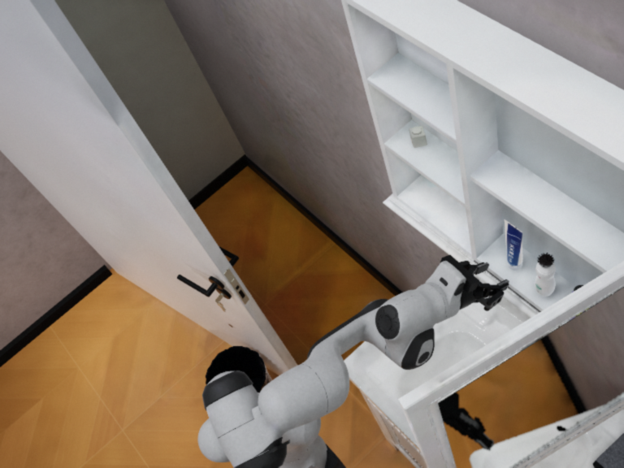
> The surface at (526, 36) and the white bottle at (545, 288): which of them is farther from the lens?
the white bottle at (545, 288)
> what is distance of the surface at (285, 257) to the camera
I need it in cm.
340 cm
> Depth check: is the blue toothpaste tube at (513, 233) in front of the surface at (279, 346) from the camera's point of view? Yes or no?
yes
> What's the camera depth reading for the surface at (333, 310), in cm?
320 cm
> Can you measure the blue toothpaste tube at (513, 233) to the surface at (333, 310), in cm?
165 cm
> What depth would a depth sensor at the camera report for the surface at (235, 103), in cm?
313 cm
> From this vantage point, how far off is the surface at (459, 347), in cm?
224 cm
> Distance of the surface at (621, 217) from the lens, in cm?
134 cm
